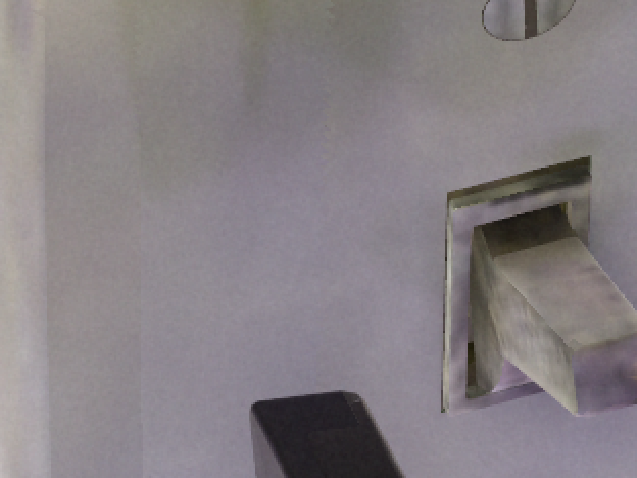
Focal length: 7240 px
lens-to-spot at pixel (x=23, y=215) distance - 49 centimetres.
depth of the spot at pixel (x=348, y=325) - 52 centimetres.
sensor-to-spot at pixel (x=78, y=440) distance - 51 centimetres.
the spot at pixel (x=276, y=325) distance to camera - 51 centimetres.
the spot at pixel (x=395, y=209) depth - 51 centimetres.
